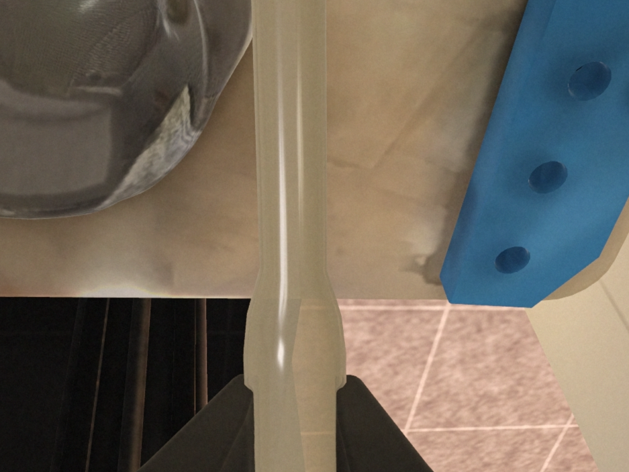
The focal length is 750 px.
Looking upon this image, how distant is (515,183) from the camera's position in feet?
0.726

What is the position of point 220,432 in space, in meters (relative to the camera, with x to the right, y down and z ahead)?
(-0.009, 0.020, 0.075)

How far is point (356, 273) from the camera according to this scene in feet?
0.850

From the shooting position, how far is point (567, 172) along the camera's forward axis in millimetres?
221

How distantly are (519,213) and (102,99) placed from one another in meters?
0.127

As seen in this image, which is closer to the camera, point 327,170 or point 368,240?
point 327,170

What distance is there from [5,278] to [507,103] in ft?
0.542

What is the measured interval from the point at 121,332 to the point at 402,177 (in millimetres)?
400

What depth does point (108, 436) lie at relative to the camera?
50.9 cm

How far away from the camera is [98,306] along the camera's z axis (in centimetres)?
57.9

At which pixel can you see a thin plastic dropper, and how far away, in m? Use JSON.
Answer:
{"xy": [293, 375], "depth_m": 0.087}

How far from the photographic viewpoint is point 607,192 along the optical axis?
0.228 metres

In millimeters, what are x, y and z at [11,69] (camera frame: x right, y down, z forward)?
(-79, -43, 194)

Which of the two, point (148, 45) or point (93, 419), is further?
point (93, 419)

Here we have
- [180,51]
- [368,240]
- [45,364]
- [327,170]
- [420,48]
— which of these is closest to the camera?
[180,51]

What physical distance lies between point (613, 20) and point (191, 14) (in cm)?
10.6

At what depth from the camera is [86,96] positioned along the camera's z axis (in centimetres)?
20.2

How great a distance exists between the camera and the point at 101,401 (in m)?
0.530
